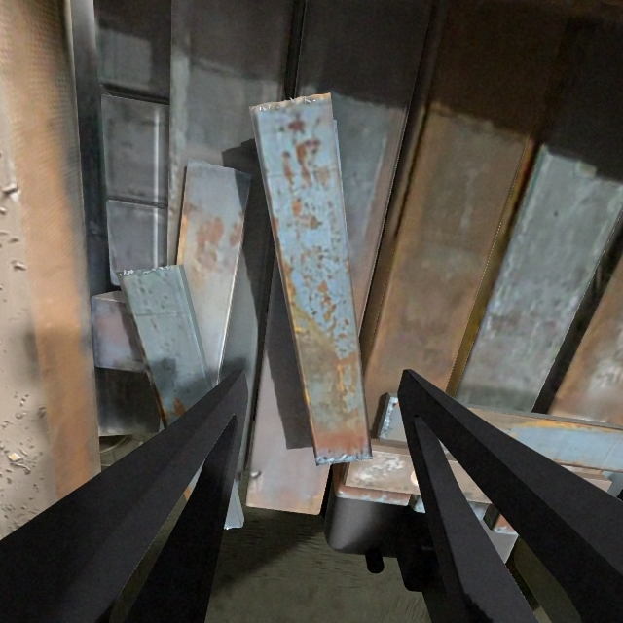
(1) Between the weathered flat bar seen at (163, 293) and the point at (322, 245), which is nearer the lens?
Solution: point at (322, 245)
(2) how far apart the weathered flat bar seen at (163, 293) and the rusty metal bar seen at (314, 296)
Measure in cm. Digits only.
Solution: 10.3
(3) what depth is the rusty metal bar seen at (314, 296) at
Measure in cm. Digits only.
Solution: 15.1
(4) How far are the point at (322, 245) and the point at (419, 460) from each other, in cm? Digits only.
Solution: 11.2
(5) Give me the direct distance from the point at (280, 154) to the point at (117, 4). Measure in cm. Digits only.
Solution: 17.5
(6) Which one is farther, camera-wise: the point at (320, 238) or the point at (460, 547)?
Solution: point at (320, 238)
